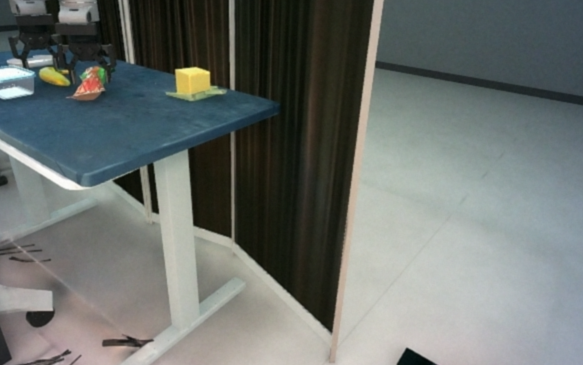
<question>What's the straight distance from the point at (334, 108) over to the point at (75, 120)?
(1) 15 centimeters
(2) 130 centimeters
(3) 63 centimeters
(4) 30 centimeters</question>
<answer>(3) 63 centimeters</answer>
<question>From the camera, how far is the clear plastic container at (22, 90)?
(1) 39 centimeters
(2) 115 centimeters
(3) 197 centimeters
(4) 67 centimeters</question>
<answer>(2) 115 centimeters</answer>
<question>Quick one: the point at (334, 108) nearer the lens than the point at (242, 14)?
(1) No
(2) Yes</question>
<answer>(2) Yes</answer>
